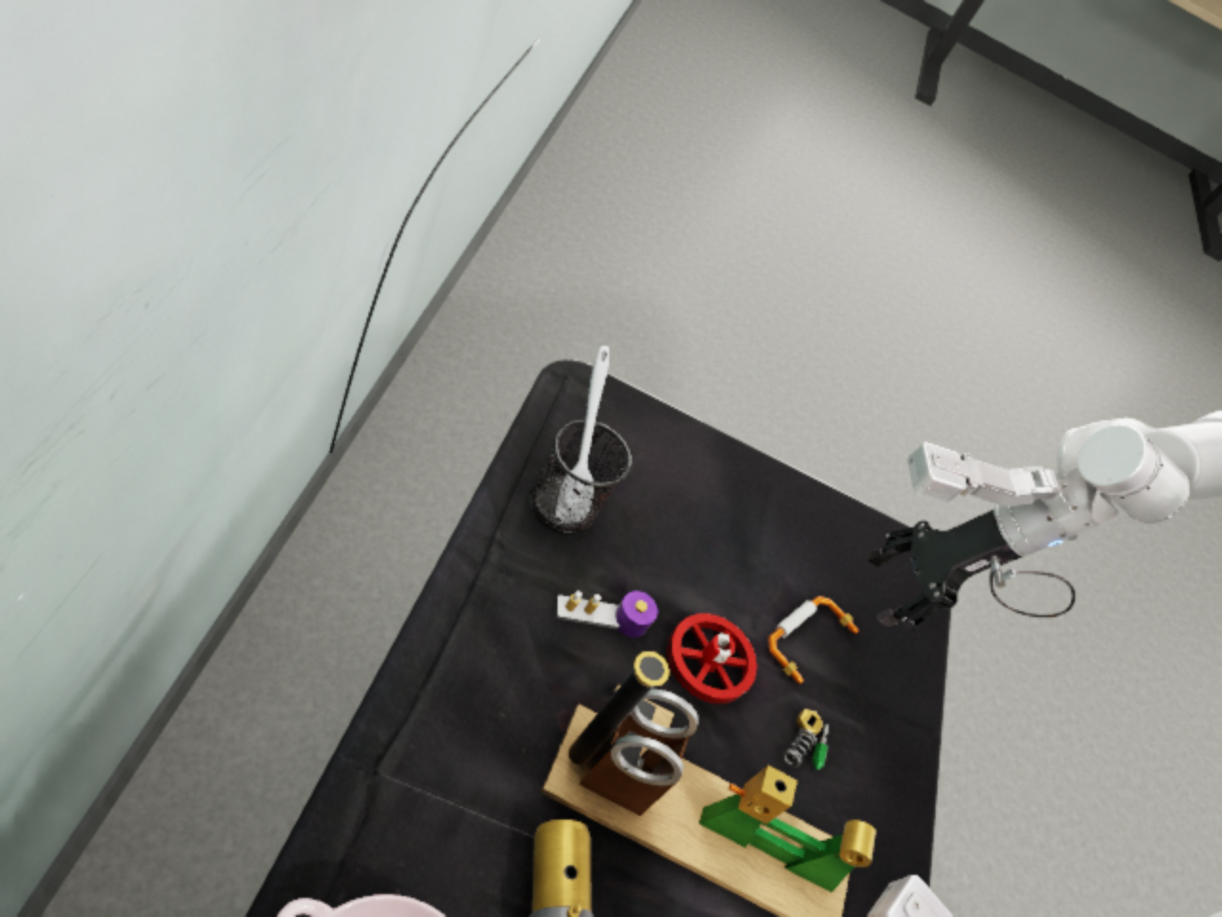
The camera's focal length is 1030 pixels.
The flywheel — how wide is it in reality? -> Something like 9.9 centimeters.
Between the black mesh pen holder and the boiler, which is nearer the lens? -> The boiler sits closer.
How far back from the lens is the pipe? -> Somewhere near 118.1 centimeters.
